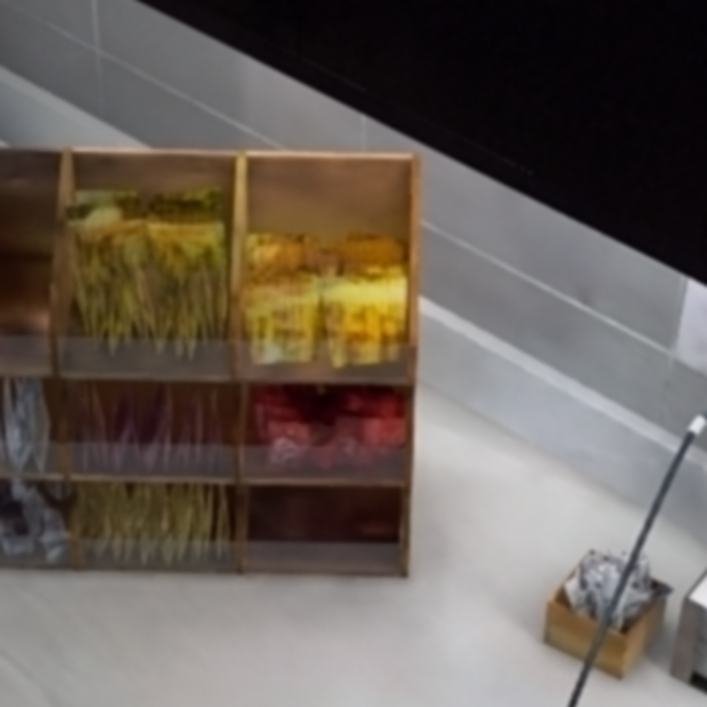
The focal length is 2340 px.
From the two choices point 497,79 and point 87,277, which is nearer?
point 497,79

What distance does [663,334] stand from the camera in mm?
2337

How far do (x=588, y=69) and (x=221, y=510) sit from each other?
2.451 ft

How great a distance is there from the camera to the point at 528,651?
2305mm

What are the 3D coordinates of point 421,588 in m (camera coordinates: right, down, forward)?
(0.069, 0.239, 2.367)

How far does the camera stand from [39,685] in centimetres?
226.0

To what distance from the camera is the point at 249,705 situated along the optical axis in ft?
7.37

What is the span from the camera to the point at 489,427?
2550 millimetres

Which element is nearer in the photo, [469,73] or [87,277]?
[469,73]

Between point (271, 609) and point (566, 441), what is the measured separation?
38.0 cm

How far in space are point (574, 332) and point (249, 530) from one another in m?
0.39

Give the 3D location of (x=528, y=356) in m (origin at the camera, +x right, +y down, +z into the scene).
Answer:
(0.186, 0.003, 2.490)

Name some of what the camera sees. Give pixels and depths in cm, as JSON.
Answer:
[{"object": "bluish-white packets", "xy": [19, 427], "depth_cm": 224.3}, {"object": "creamer cups", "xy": [29, 514], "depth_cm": 237.0}, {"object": "yellow packets", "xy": [273, 299], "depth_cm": 216.0}]

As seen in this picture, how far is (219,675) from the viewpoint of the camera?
7.460 feet

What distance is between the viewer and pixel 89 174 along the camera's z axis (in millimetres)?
2260

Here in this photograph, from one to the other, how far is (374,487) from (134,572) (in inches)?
10.80

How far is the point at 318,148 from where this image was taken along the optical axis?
255.3 centimetres
